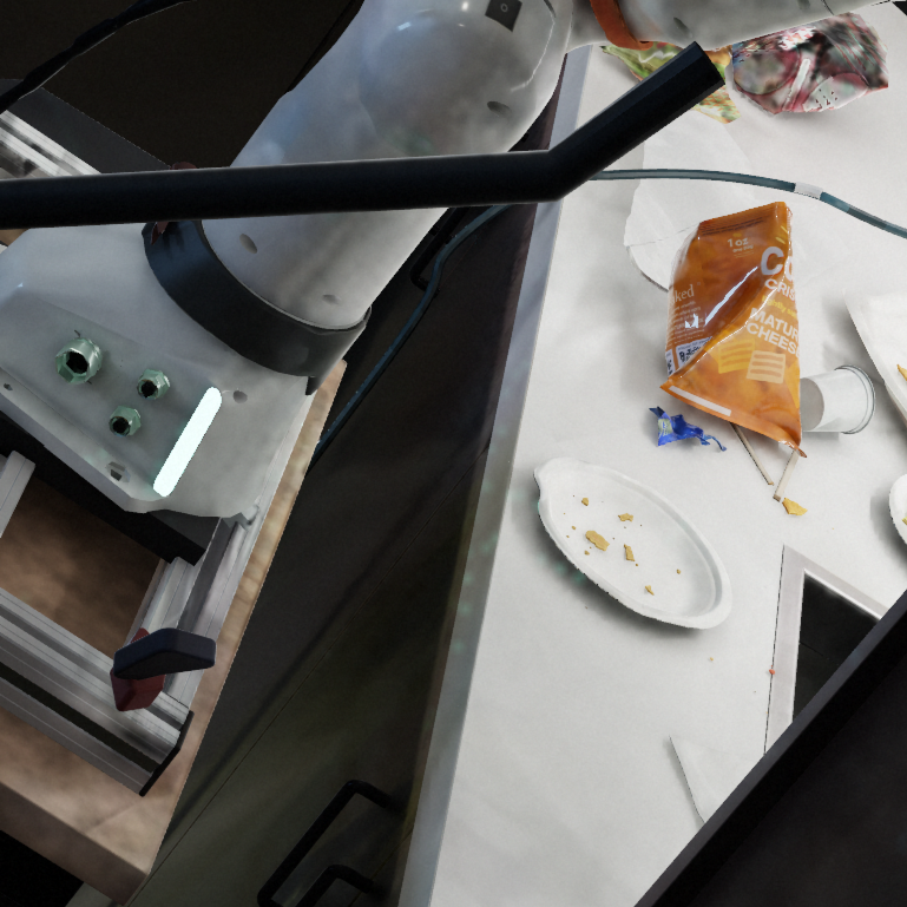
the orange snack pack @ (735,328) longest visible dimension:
0.14 meters
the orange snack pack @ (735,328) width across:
0.09 meters
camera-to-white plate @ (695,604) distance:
2.94 meters
